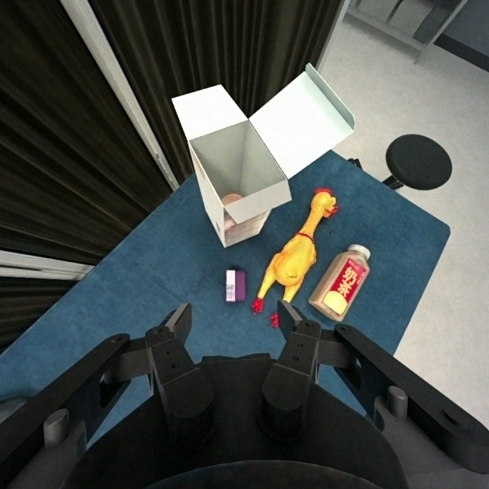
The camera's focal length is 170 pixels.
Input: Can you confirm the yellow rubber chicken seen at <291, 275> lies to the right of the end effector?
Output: Yep
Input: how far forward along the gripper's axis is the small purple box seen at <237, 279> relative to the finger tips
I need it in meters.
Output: 0.197
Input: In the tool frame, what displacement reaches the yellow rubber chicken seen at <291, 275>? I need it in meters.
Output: 0.108 to the right, 0.012 down, 0.171 forward
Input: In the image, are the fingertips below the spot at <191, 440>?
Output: Nope
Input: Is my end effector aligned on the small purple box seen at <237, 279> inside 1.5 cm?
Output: Nope
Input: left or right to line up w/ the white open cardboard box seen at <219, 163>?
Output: left
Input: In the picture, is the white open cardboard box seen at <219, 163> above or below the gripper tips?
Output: Above
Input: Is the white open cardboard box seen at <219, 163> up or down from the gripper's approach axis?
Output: up
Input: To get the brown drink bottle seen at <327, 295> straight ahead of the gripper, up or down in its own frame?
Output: down
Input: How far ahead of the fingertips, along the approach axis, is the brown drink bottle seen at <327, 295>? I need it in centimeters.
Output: 17.1
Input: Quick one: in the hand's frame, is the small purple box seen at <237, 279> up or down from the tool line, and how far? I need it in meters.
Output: 0.024 down
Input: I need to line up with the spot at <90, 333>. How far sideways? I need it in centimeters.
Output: 27.5 to the left
